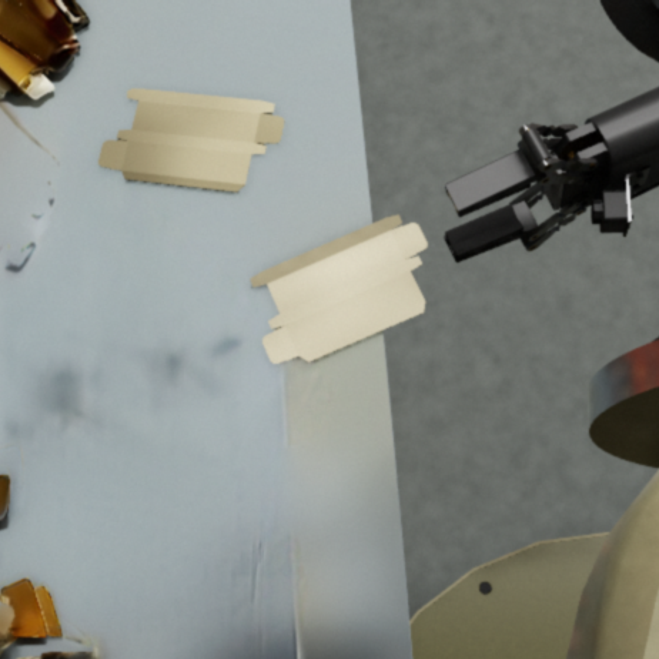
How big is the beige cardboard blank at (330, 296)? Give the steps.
Real size ≈ 12.4 cm
Opposite edges: (269, 323), (420, 258)
Apparent size = sqrt((420 - 269)^2 + (323 - 258)^2) = 164 px
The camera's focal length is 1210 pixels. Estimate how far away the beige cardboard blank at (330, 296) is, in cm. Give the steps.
Depth = focal length * real size / apparent size = 1210 * 12.4 / 164 = 91.5 cm
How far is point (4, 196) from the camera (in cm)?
98.4
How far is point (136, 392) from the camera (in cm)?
91.3
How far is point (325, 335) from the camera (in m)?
0.903
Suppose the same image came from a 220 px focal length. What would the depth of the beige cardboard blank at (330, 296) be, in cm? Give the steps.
Depth = focal length * real size / apparent size = 220 * 12.4 / 164 = 16.6 cm
